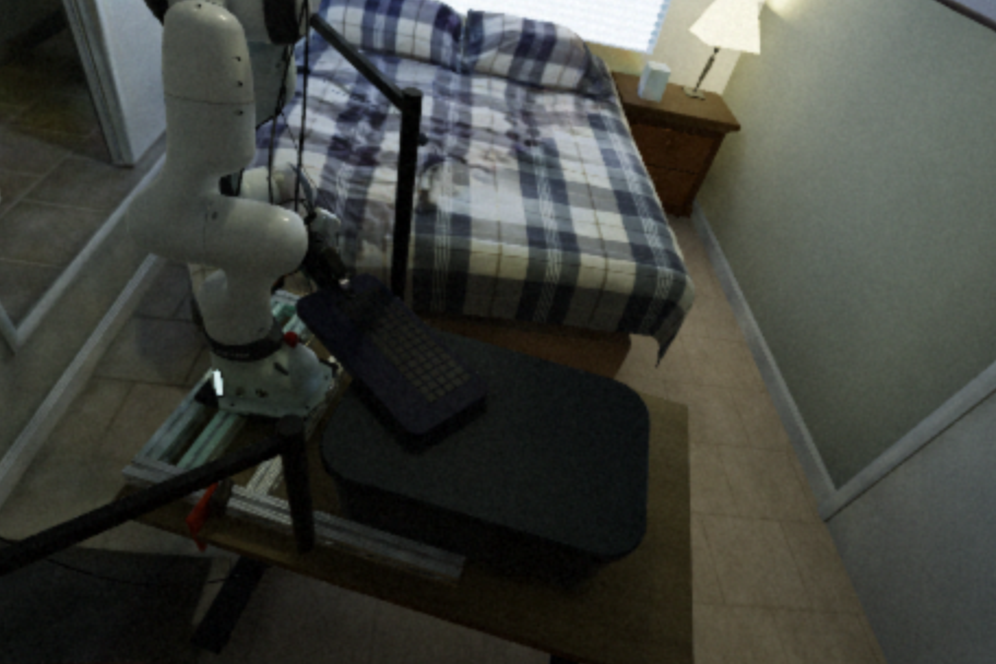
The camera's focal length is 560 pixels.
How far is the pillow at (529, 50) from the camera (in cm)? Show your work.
Actual span ≈ 65.5 cm
Opposite edges: (463, 37), (598, 64)
Apparent span = √((598 - 463)² + (64 - 37)²) = 138 px
Distance from the camera = focal length · actual span / apparent span = 560 · 65.5 / 138 = 265.8 cm
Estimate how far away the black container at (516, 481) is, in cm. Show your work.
Actual span ≈ 51.3 cm
Opposite edges: (336, 407), (646, 500)
Apparent span = √((646 - 336)² + (500 - 407)²) = 324 px
Distance from the camera = focal length · actual span / apparent span = 560 · 51.3 / 324 = 88.7 cm
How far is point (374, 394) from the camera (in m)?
0.898
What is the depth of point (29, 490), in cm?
160.9
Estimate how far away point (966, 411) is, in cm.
156.6
